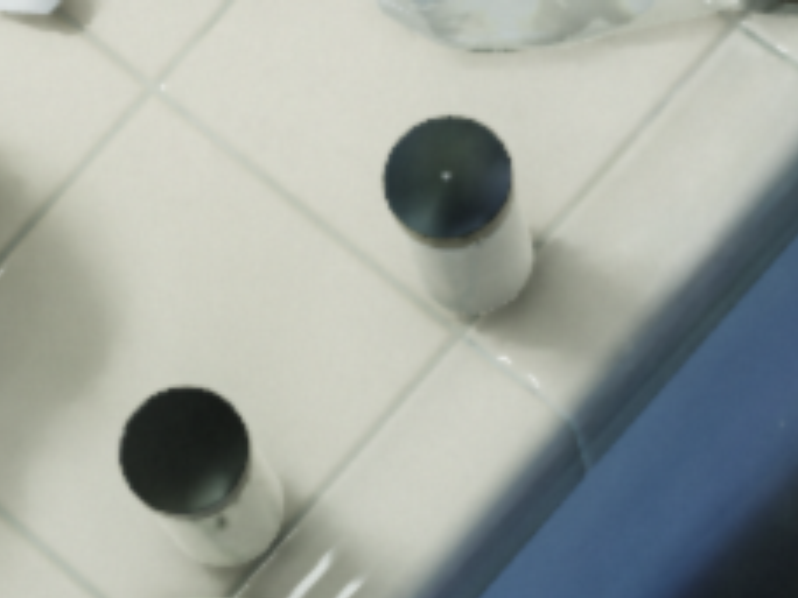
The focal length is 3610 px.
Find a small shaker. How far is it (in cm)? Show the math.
Pixel: (484, 267)
Opposite edges: (417, 278), (531, 240)
Size in the image = √((531 − 417)² + (278 − 240)²) = 120 px
True size ≈ 4.3 cm
Distance from the camera = focal length × true size / size in the image = 3610 × 4.3 / 120 = 129.4 cm
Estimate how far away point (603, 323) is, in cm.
128.2
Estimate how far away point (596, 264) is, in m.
1.292
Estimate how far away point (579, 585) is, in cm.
149.3
